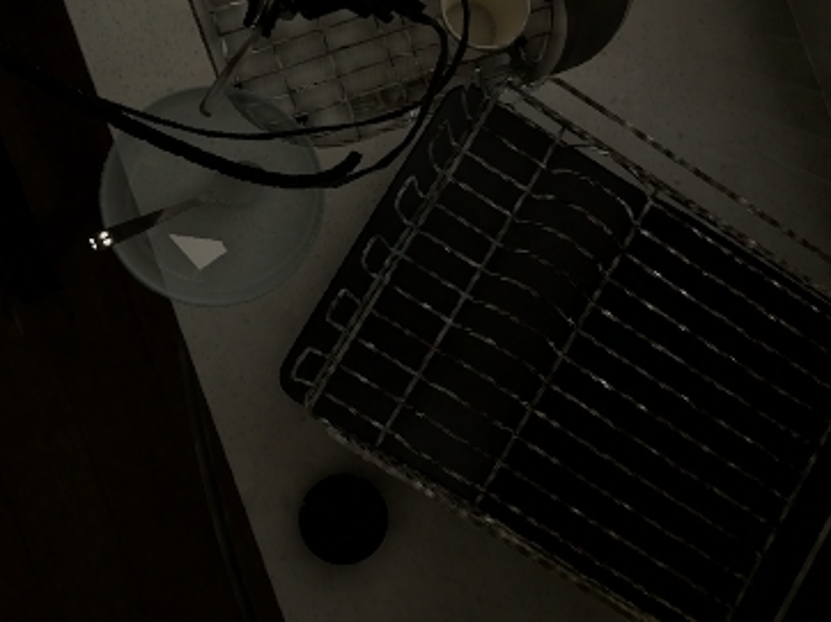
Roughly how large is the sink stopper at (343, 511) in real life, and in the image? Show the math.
Real size ≈ 7.4 cm
Endpoints: (343, 473), (343, 564)
Size in pixels = 564 - 473 = 91 px
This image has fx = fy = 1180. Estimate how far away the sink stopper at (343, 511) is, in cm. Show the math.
Distance = focal length × real size / size in pixels = 1180 × 7.4 / 91 = 96.0 cm
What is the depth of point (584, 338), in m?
0.99
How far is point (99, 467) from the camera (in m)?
1.86
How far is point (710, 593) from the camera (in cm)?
95.9
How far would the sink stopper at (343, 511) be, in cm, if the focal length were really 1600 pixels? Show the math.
Distance = focal length × real size / size in pixels = 1600 × 7.4 / 91 = 130.1 cm
